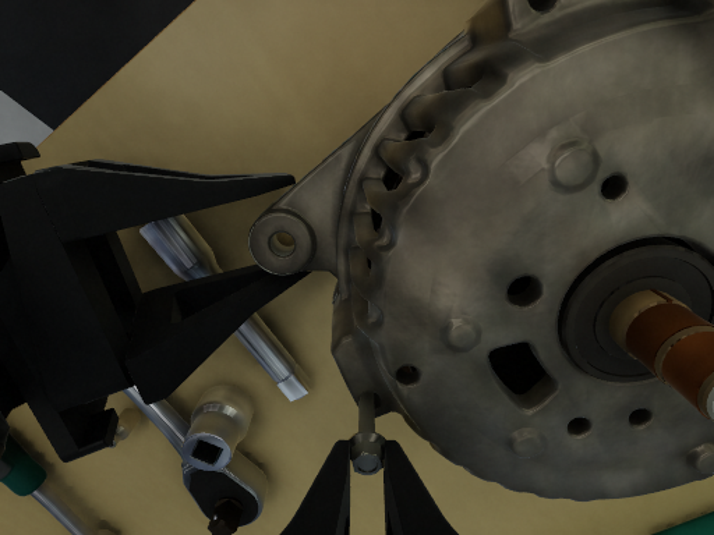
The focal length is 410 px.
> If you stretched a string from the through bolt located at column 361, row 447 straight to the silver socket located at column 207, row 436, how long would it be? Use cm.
15.3 centimetres.
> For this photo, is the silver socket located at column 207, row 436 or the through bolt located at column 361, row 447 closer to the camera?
The through bolt.
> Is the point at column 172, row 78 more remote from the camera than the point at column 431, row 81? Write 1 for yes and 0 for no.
1
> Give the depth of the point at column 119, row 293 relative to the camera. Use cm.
16.9 centimetres.
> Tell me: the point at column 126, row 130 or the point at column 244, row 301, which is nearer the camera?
The point at column 244, row 301.
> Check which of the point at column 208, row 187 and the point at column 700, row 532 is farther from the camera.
The point at column 700, row 532.
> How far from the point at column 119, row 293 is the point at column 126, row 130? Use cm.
8.3 centimetres.
